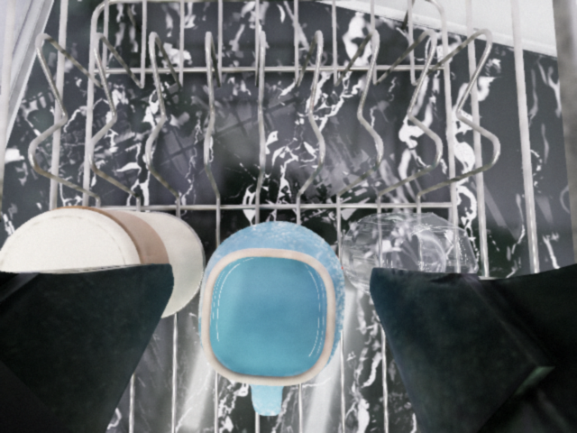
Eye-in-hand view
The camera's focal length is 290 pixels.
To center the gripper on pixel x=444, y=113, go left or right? right
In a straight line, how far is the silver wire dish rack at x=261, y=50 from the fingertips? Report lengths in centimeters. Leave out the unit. 11.5
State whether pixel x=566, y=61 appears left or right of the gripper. right
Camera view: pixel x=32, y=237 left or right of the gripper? left
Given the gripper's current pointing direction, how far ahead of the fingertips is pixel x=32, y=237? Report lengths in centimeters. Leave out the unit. 1.7
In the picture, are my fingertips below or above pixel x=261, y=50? below
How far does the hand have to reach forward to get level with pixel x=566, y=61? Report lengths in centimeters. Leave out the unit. 7.3
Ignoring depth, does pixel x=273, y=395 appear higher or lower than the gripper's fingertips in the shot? lower
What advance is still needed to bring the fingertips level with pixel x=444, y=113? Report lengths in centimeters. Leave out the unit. 17.7
